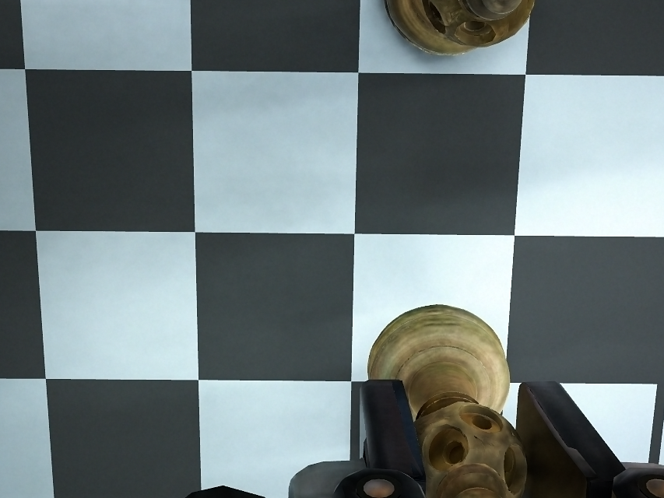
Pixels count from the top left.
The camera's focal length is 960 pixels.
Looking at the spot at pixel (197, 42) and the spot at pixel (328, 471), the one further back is the spot at pixel (197, 42).
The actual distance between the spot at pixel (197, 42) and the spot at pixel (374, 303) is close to 78 millimeters.
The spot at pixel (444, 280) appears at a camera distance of 242 millimeters.
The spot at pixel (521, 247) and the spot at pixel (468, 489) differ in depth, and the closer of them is the spot at pixel (468, 489).
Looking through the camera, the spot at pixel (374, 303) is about 243 millimeters away.
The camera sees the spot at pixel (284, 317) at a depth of 244 millimeters.
